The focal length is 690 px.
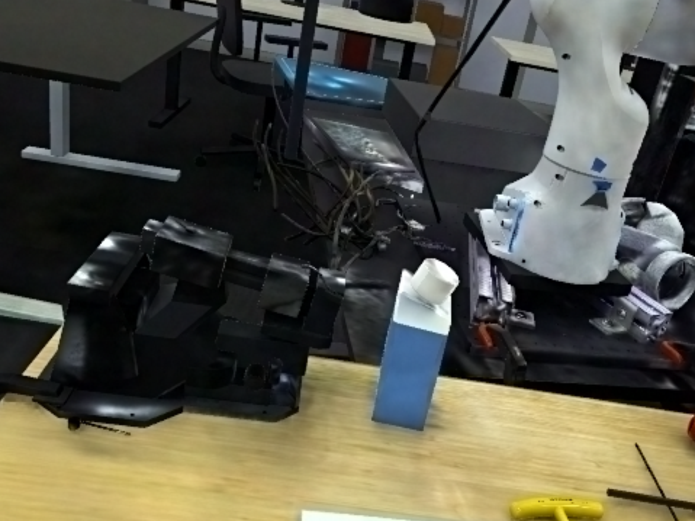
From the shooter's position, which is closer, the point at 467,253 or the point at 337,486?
the point at 337,486

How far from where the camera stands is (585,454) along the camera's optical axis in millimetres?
639

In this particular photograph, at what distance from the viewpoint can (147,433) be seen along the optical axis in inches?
22.73

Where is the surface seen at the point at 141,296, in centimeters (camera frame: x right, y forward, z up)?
(-17.4, 59.7, -3.1)

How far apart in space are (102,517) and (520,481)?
1.097 feet

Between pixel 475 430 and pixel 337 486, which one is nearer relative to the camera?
pixel 337 486

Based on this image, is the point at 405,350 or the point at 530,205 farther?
the point at 530,205

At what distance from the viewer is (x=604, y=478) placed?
613mm

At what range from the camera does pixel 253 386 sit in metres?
0.607

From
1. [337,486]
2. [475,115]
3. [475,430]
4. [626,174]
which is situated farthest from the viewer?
[475,115]

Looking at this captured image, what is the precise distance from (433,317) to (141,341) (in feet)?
0.799

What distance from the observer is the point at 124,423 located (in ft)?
1.902

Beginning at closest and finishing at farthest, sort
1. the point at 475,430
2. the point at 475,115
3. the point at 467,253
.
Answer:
1. the point at 475,430
2. the point at 467,253
3. the point at 475,115

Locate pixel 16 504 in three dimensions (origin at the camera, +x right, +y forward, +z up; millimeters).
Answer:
(-229, 494, -169)

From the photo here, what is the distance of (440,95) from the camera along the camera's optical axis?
793 mm

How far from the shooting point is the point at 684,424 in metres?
0.709

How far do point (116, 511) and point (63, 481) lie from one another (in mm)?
51

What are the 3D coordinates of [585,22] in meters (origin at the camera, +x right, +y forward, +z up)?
(0.260, 0.747, 0.260)

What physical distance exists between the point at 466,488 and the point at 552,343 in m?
0.304

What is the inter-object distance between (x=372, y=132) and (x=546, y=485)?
1.032 meters

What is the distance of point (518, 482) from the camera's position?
1.938 feet

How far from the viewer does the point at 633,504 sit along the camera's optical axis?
0.588 metres

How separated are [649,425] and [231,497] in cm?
43.0
